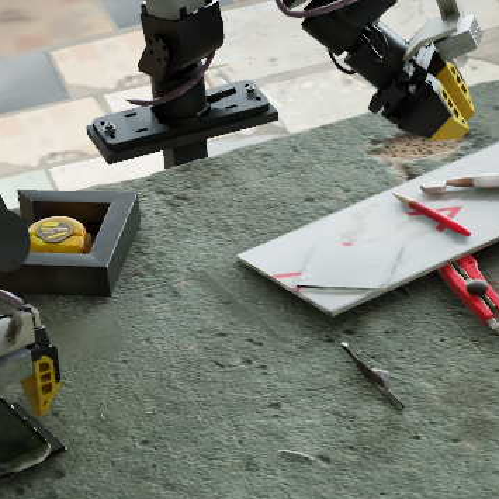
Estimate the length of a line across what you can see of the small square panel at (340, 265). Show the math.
Actual span ~ 9.2 cm
Opposite edges: (306, 264), (394, 267)
Apparent span = sqrt((394 - 306)**2 + (267 - 264)**2) = 88 px
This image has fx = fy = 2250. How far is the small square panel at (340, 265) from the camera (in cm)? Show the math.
Depth = focal length * actual span / apparent span = 2250 * 9.2 / 88 = 235.2 cm
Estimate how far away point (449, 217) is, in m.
2.354
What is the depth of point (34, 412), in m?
2.118
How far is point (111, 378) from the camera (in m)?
2.191
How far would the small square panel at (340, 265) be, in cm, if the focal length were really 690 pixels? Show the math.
Depth = focal length * actual span / apparent span = 690 * 9.2 / 88 = 72.1 cm
